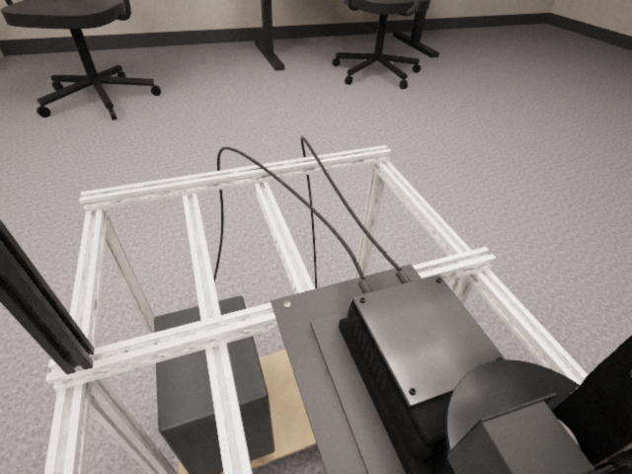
Input: Identify the one closer to the camera: the point at x=488, y=246 or the point at x=597, y=306.
A) the point at x=597, y=306
B) the point at x=488, y=246
Output: A
Input: please estimate depth for the point at x=277, y=210
A) 1.09 m
B) 0.50 m
Output: B
Input: The point at x=288, y=316 is it farther from camera than the point at x=268, y=269?
A) No
B) Yes
Output: A
Input: closer one? the point at x=400, y=169 / the point at x=416, y=237
A) the point at x=400, y=169
B) the point at x=416, y=237
Output: B
Input: Estimate the real-world distance between the point at x=400, y=169 and the point at x=488, y=246.
A) 3.85 m
B) 0.56 m
C) 1.06 m
D) 2.02 m
Output: B
Input: Distance of the point at x=288, y=316 relative to the point at x=277, y=210?
A) 0.39 m
B) 0.79 m
C) 0.19 m
Output: C
